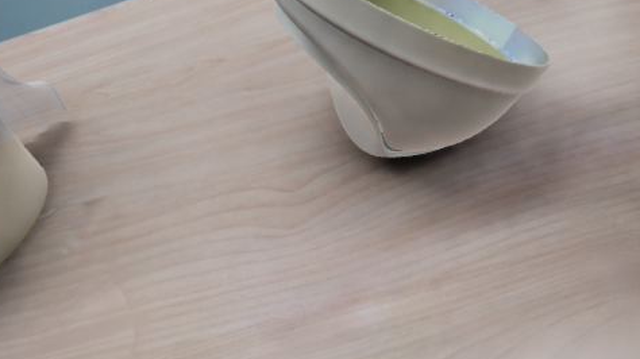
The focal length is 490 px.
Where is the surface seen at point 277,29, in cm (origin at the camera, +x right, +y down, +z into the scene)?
(-3.5, -12.3, 39.3)

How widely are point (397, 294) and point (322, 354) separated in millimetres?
40

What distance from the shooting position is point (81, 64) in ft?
1.426

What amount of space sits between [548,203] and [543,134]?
0.045 meters

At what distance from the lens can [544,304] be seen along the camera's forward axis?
0.649 feet

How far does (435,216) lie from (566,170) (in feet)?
0.211

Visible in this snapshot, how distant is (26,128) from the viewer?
379mm

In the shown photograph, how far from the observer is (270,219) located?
0.843ft

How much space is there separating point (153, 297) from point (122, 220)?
0.064 meters

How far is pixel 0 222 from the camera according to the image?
0.894 ft

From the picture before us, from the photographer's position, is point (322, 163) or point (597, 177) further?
point (322, 163)

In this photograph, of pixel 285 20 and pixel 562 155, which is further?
pixel 562 155

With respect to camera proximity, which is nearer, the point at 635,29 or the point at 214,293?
the point at 214,293

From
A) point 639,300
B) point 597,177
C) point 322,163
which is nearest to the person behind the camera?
point 639,300

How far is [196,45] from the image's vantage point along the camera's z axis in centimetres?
40.7

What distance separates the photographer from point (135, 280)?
0.818 ft

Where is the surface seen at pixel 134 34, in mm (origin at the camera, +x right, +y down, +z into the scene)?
(-178, -139, 451)

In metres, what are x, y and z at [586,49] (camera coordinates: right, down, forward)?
(0.153, -0.075, 0.291)

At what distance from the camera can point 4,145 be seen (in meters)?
0.281

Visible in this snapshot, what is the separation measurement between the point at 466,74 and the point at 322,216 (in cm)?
10.3

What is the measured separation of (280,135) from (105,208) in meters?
0.116

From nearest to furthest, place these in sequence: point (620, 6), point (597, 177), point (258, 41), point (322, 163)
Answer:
point (597, 177) → point (322, 163) → point (620, 6) → point (258, 41)

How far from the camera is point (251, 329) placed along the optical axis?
0.710ft
